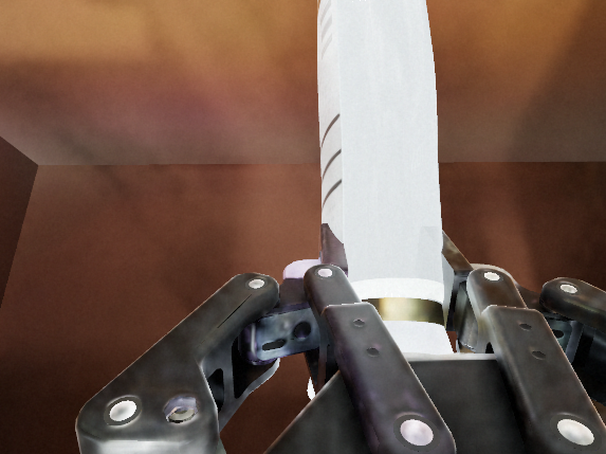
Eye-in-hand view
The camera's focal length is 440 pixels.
Prompt: How far does the point at x=437, y=371 lie from the point of view of this shot? Answer in cm. Roughly is fine.
Response: 9 cm.

Prompt: Estimate the extra distance from the camera to the point at x=283, y=149 compared with the point at x=134, y=48. Answer in cm. Roughly is fine.
Response: 12 cm.

Prompt: Estimate how far from the lens the point at x=271, y=345 is. Answer in cm. Roughly is fine.
Response: 12 cm.

